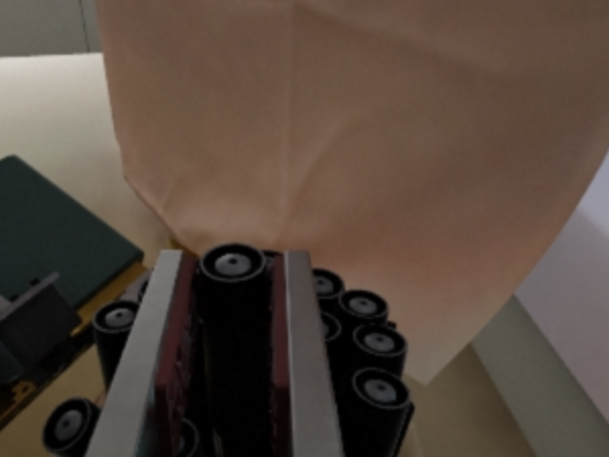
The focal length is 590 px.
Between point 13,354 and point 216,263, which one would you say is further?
point 13,354

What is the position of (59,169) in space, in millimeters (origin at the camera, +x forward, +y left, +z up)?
(534, 228, 54)

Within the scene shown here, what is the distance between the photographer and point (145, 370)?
9.1 cm

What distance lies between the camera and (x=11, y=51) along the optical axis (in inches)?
71.16

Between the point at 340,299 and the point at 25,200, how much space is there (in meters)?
0.152

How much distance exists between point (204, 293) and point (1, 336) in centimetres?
8.2

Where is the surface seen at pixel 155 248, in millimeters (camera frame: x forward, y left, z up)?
(430, 112, -15)

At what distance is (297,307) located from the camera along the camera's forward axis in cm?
10.7

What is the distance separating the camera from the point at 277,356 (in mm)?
96

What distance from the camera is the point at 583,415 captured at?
1.017 metres

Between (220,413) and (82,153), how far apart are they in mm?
488

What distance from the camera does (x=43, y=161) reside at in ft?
1.796

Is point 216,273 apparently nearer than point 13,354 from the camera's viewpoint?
Yes

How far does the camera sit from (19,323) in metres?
0.167

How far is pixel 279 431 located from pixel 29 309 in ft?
0.359

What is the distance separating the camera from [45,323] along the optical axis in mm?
173
